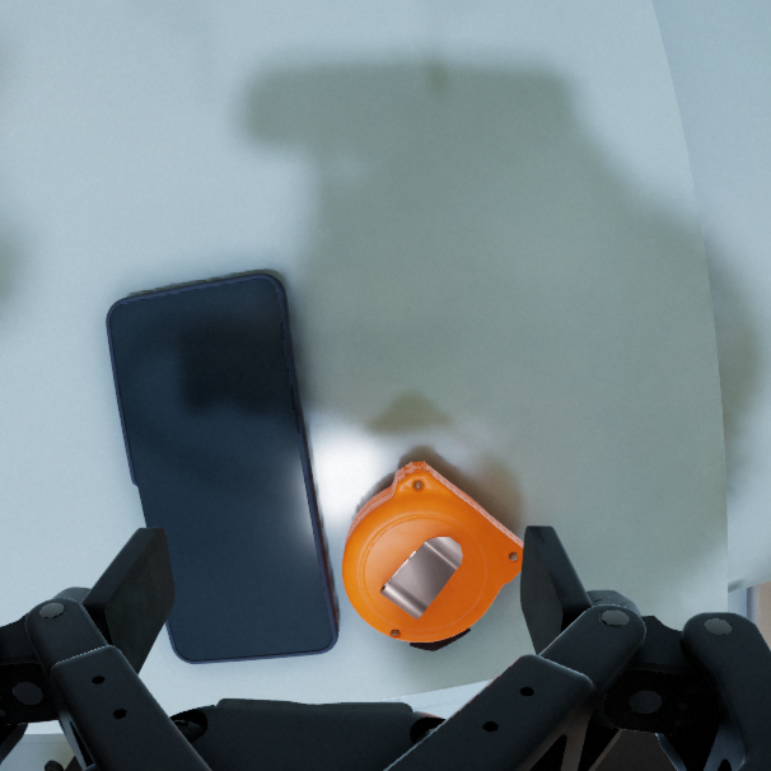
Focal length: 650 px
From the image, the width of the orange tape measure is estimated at 7 cm.
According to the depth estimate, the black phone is 26 cm from the camera.
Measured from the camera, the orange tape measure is 26 cm away.
